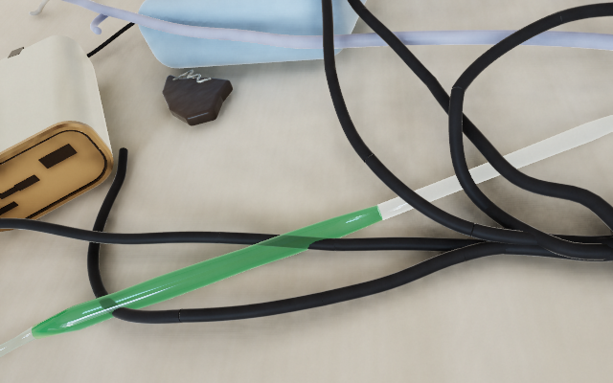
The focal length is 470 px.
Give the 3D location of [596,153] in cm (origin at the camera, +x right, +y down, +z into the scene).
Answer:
(8.8, -1.1, 14.4)

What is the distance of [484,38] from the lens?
0.524ft

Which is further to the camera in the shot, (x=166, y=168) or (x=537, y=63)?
(x=166, y=168)

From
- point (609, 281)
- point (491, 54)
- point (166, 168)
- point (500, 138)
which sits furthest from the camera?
point (166, 168)

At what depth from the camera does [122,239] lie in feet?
0.528

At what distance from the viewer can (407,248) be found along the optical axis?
0.449 feet

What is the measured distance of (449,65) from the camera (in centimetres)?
19.3

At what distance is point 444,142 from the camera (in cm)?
16.5

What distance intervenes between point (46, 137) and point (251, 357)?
0.117 m

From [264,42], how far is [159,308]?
111 mm

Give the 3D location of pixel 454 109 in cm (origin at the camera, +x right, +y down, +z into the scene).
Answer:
(4.2, -2.3, 13.6)

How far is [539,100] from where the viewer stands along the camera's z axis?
0.543 ft

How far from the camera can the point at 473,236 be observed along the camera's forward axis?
12.8 centimetres

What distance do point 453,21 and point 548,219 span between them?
11.7cm

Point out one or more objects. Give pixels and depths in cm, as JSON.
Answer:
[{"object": "black cable", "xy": [211, 316], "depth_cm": 13.2}, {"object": "dark brown faceted block", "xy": [177, 92], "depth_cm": 22.9}, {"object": "translucent green stick", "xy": [126, 299], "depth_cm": 14.7}, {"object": "long thin lavender strand", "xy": [219, 33], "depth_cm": 20.4}]

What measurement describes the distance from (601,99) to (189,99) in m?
0.166

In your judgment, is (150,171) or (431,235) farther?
(150,171)

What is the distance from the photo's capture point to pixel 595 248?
114 millimetres
